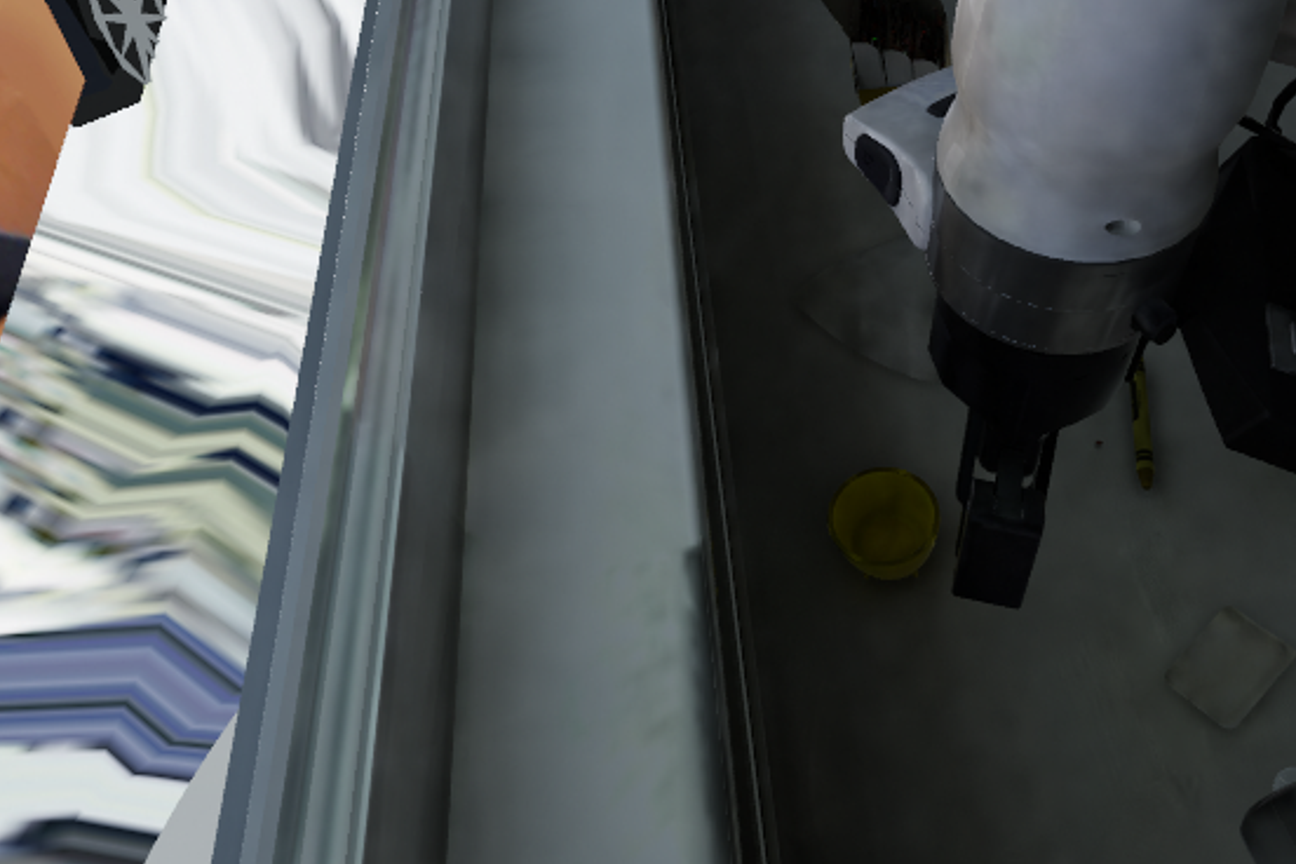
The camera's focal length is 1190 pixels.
check: width of the yellow cup at <891, 510> < 2.4 cm? Write 1 for yes and 0 for no. -> 0
What's the distance to the yellow cup at <891, 510> from the camera position? A rough figure will do. -> 67 cm
